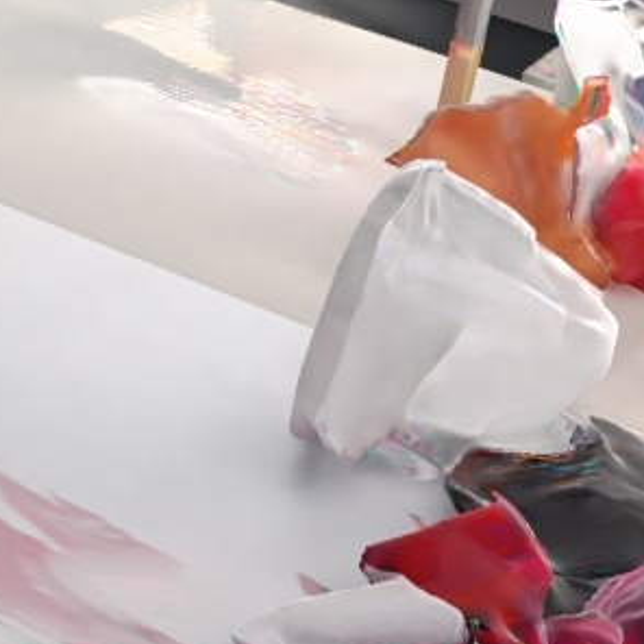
[request] Tell me how wide the white plastic sack at pixel column 390, row 333 is. In feet, please.
[reply] 0.8
[request] What's the distance from my viewpoint to the white plastic sack at pixel column 390, row 333? In feet, please.
[reply] 6.2
